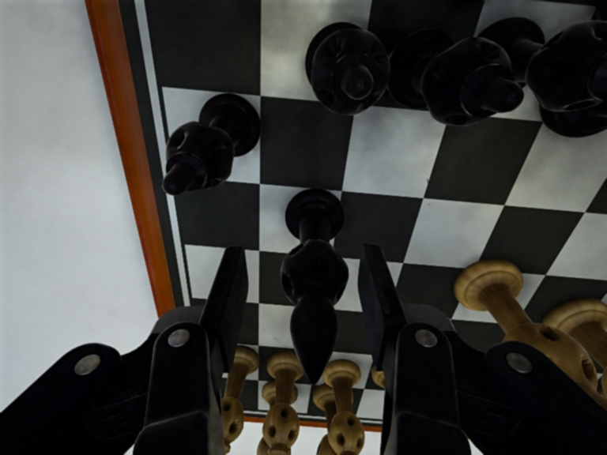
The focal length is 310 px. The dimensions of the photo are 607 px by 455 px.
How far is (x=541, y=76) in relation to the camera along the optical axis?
84 millimetres

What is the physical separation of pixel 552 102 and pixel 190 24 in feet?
0.401

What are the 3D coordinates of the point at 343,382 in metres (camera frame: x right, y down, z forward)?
(0.027, 0.103, 0.208)

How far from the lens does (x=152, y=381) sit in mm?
64

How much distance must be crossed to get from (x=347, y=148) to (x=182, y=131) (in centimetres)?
7.3

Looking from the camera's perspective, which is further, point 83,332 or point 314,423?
point 314,423

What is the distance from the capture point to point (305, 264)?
10.6 centimetres

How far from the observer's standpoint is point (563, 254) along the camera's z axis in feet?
0.544

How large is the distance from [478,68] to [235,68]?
90mm

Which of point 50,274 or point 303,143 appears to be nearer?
point 303,143

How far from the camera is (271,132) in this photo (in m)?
0.138

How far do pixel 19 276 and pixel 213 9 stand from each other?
0.210 metres

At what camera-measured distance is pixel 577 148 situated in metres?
0.137

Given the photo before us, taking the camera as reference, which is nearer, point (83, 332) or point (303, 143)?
point (303, 143)

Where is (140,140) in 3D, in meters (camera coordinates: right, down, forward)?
(-0.073, -0.039, 0.141)

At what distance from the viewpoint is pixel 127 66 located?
0.125m

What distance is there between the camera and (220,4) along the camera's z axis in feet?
0.375
